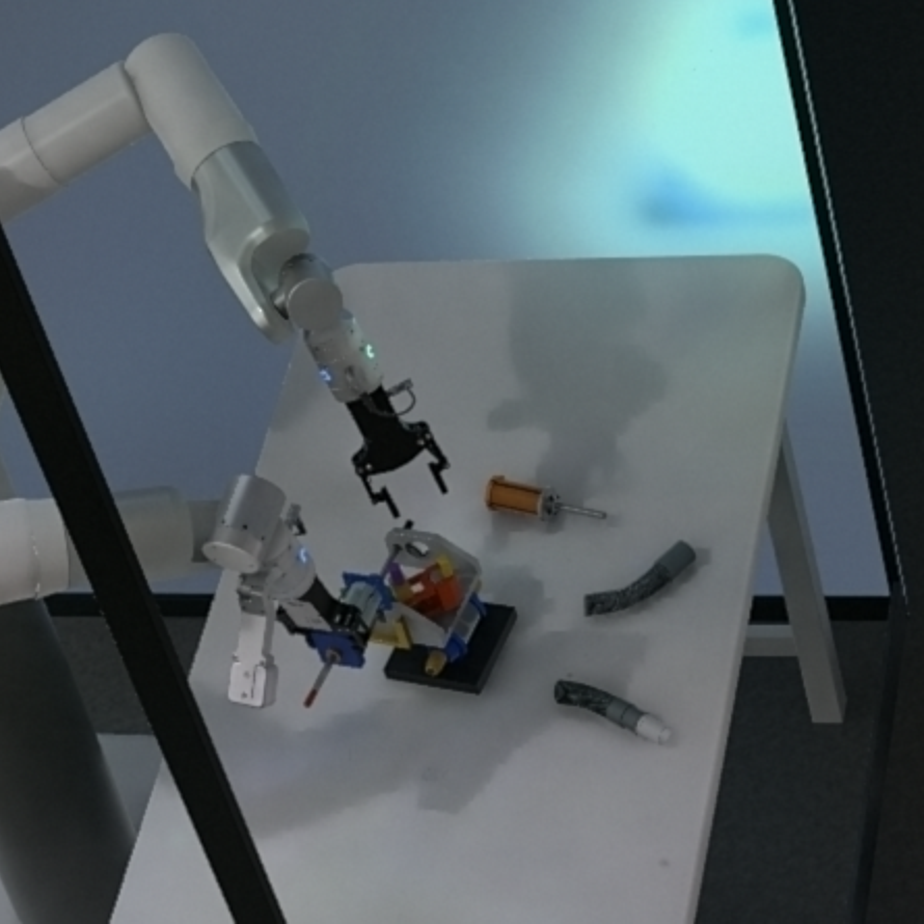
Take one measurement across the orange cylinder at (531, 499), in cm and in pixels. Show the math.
Actual size ≈ 13.9 cm
Endpoints: (486, 491), (605, 514)
Apparent size = sqrt((605 - 486)^2 + (514 - 491)^2) = 121 px
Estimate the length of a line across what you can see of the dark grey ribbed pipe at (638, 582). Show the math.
Actual size ≈ 13.8 cm
Endpoints: (583, 614), (695, 551)
Apparent size = sqrt((695 - 583)^2 + (614 - 551)^2) = 129 px
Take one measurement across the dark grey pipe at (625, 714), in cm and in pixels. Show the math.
Actual size ≈ 13.6 cm
Endpoints: (554, 686), (670, 733)
Apparent size = sqrt((670 - 554)^2 + (733 - 686)^2) = 125 px
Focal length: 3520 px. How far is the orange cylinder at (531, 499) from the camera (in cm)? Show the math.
Distance from the camera = focal length * actual size / apparent size = 3520 * 13.9 / 121 = 404.4 cm
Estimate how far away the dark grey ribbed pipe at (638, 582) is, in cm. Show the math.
Distance from the camera = focal length * actual size / apparent size = 3520 * 13.8 / 129 = 376.6 cm
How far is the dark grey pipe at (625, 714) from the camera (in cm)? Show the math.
Distance from the camera = focal length * actual size / apparent size = 3520 * 13.6 / 125 = 383.0 cm
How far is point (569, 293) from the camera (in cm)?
412.2
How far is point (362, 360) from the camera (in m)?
3.630
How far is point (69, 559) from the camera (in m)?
3.355
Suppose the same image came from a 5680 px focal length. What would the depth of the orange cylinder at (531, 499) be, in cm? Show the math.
Distance from the camera = focal length * actual size / apparent size = 5680 * 13.9 / 121 = 652.5 cm
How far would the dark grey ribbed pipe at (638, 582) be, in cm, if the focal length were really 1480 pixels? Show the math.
Distance from the camera = focal length * actual size / apparent size = 1480 * 13.8 / 129 = 158.3 cm
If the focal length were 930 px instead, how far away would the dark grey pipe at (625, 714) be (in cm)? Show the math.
Distance from the camera = focal length * actual size / apparent size = 930 * 13.6 / 125 = 101.2 cm
